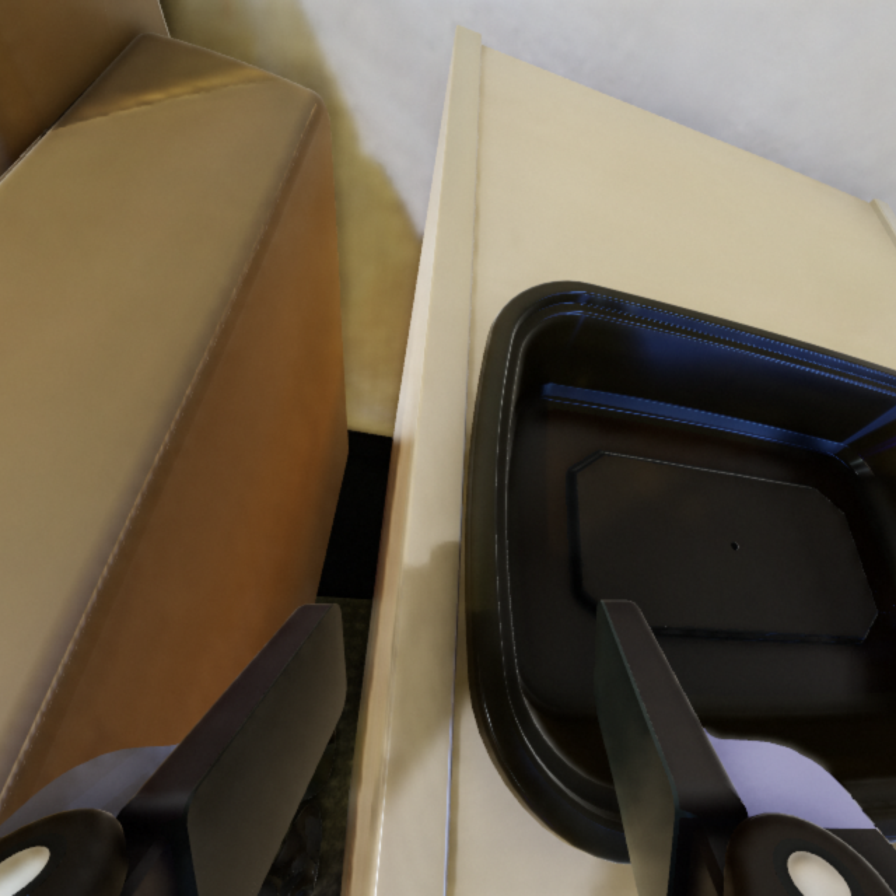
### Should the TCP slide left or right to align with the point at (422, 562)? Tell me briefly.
That's left.

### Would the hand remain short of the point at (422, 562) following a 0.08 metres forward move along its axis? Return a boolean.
False

